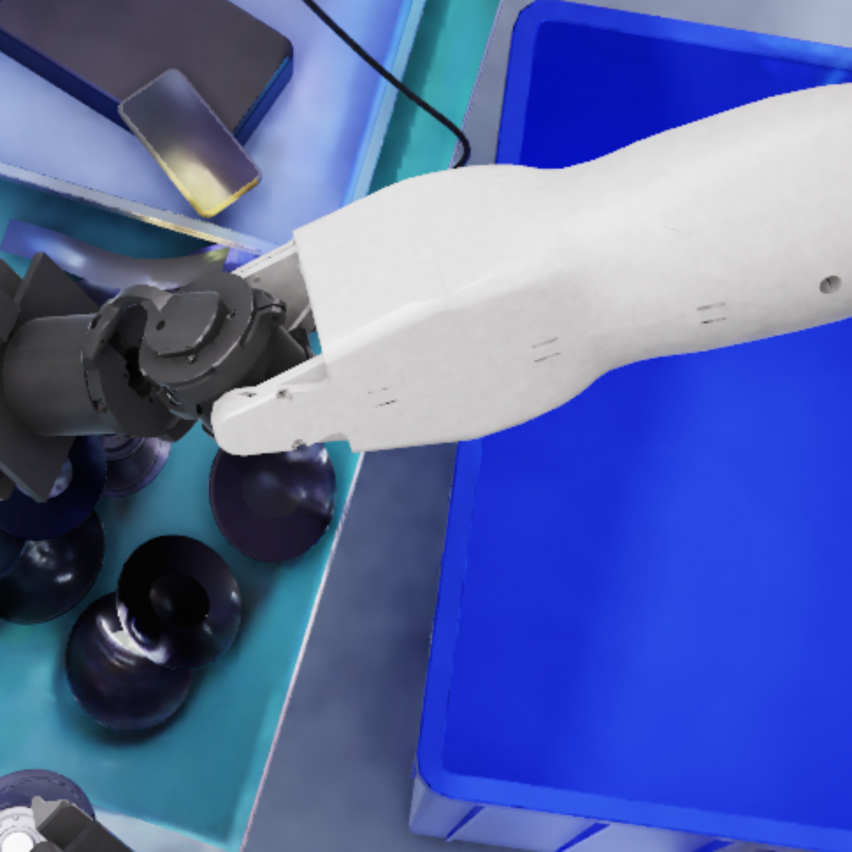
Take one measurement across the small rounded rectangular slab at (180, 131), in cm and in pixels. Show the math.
Actual size ≈ 8.2 cm
Edge pixels: (143, 86), (236, 199)
Size in the image = √((236 − 143)² + (199 − 86)²) = 146 px
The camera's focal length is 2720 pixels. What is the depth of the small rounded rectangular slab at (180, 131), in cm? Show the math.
Depth = focal length × actual size ÷ size in the image = 2720 × 8.2 ÷ 146 = 152.8 cm
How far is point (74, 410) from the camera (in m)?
1.27
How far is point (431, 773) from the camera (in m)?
1.79
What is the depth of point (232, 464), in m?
1.47
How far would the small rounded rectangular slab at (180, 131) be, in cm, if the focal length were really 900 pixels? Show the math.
Depth = focal length × actual size ÷ size in the image = 900 × 8.2 ÷ 146 = 50.5 cm
